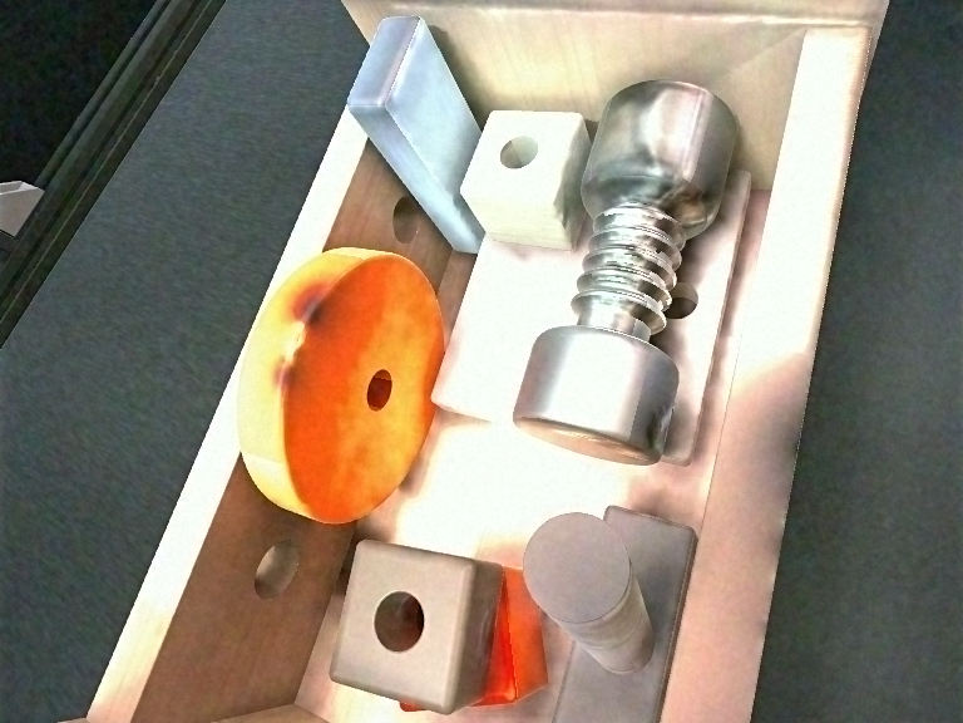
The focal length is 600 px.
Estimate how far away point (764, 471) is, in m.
0.100
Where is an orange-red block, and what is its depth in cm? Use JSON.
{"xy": [524, 674], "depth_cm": 13.8}
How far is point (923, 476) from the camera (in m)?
0.154
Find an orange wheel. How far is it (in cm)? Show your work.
Pixel: (378, 316)
Opposite edges: (316, 520), (362, 248)
Size in the image = sqrt((362 - 316)**2 + (520 - 248)**2) = 276 px
Actual size ~ 6.6 cm
Distance from the camera = focal length * actual size / size in the image = 600 * 6.6 / 276 = 14.3 cm
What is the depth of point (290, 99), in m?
0.294
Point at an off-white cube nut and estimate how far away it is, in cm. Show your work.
Pixel: (538, 206)
Opposite edges: (520, 244), (530, 111)
Size in the image = sqrt((530 - 520)**2 + (244 - 111)**2) = 133 px
Actual size ~ 3.8 cm
Distance from the camera = focal length * actual size / size in the image = 600 * 3.8 / 133 = 17.1 cm
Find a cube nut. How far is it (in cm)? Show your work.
Pixel: (457, 635)
Opposite edges: (341, 614), (492, 642)
Size in the image = sqrt((492 - 341)**2 + (642 - 614)**2) = 154 px
Actual size ~ 3.3 cm
Distance from the camera = focal length * actual size / size in the image = 600 * 3.3 / 154 = 12.9 cm
